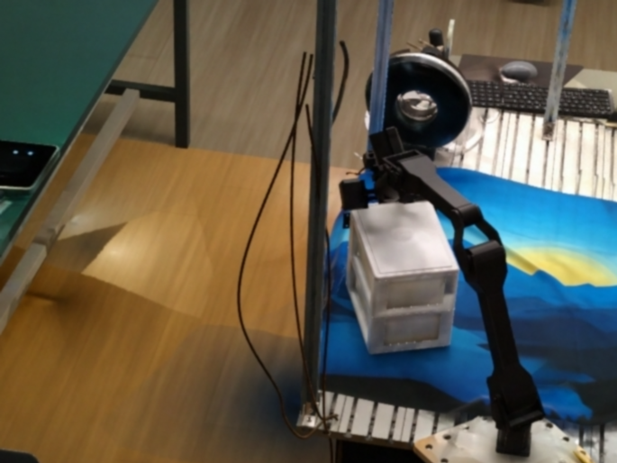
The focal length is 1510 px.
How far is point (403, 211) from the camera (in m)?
3.08
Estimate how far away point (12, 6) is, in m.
3.98
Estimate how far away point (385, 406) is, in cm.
291.7
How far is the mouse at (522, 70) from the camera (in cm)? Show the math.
True size ≈ 9.7 cm
Edge pixels: (500, 70), (536, 70)
Size in pixels = 536 − 500 = 36 px
Distance from the camera = focal length × true size ÷ size in pixels = 1510 × 9.7 ÷ 36 = 406.9 cm
